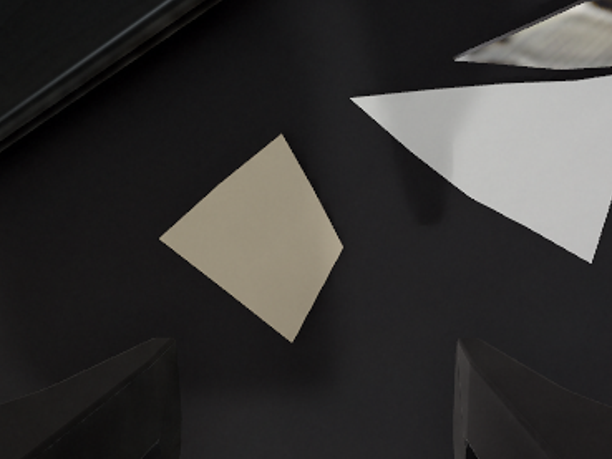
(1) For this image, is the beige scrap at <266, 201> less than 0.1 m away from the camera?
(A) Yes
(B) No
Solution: (B)
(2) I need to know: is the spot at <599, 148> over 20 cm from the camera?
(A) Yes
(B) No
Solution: (B)
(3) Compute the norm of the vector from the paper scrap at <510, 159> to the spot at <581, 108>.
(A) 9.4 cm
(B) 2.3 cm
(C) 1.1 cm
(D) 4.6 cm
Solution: (C)
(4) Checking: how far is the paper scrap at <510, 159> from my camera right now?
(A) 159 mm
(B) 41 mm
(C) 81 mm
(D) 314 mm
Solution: (A)
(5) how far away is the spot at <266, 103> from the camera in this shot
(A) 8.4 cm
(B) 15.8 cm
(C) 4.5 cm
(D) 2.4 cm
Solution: (B)
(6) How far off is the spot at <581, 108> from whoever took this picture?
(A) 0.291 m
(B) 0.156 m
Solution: (B)
